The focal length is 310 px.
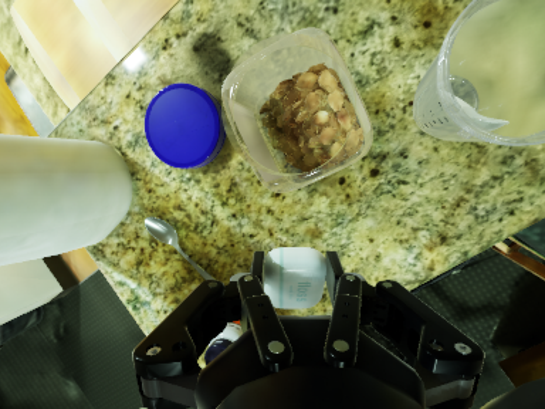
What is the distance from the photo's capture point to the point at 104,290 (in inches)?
68.53

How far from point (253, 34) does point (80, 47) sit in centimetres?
36.5

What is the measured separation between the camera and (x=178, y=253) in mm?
477

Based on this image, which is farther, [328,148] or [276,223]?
[276,223]

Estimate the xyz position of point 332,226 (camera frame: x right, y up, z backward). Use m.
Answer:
(0.081, -0.030, -0.415)

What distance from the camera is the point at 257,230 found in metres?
0.44

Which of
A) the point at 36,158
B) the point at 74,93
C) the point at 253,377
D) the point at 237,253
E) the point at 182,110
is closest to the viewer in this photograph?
the point at 253,377

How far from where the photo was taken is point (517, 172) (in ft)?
1.17

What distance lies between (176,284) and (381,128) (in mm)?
373

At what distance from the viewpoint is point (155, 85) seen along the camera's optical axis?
17.56 inches

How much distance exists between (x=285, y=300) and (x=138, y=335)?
1.81 m

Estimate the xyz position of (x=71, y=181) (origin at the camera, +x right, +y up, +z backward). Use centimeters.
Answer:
(-23.7, 2.8, -37.1)

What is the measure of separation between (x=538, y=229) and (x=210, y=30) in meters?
0.74

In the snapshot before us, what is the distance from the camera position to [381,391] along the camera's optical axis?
8.2 cm

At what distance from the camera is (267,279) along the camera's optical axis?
0.694ft

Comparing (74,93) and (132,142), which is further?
(74,93)

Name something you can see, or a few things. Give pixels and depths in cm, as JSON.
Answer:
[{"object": "metal spoon", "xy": [153, 226], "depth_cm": 46.8}, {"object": "clear plastic container", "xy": [263, 100], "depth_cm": 40.6}]

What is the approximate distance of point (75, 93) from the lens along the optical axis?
58.1cm
